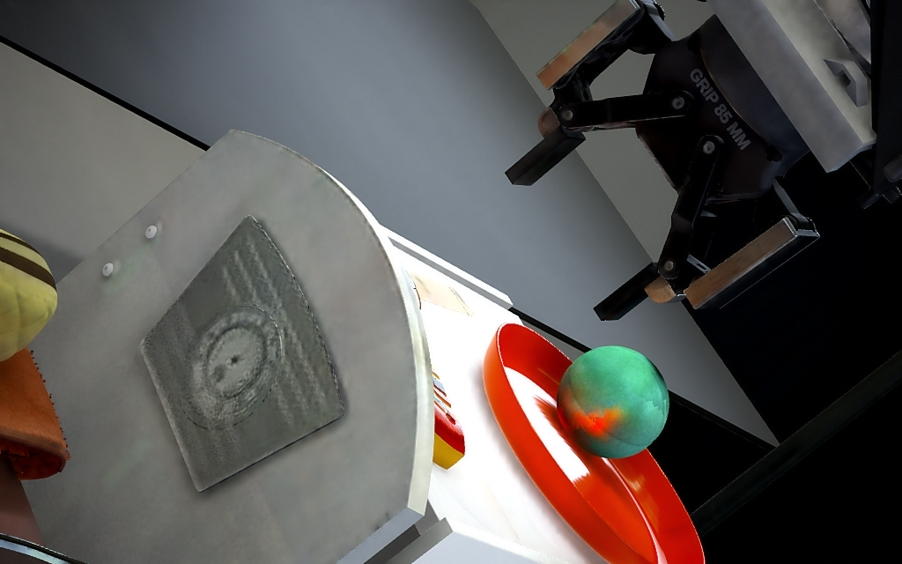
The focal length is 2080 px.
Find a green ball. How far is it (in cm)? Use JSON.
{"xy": [597, 414], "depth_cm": 120.4}
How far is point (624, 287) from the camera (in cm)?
96.5
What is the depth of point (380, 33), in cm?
219.5
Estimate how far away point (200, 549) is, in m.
0.988
